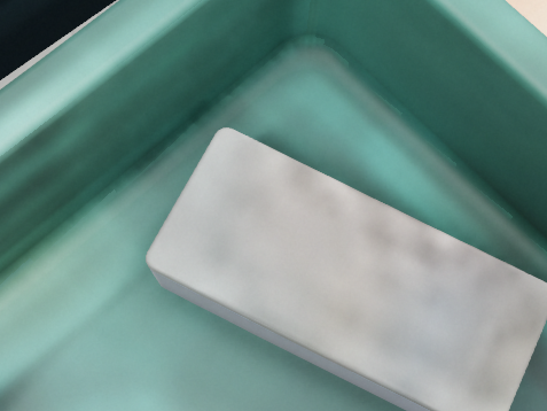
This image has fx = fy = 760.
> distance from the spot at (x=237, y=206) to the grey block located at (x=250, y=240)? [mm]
approximately 12 millimetres
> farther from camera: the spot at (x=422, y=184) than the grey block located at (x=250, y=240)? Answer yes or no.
yes
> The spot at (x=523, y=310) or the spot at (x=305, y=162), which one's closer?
the spot at (x=523, y=310)
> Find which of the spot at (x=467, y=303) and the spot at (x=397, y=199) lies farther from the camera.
the spot at (x=397, y=199)
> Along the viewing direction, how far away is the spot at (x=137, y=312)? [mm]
approximately 267 millimetres
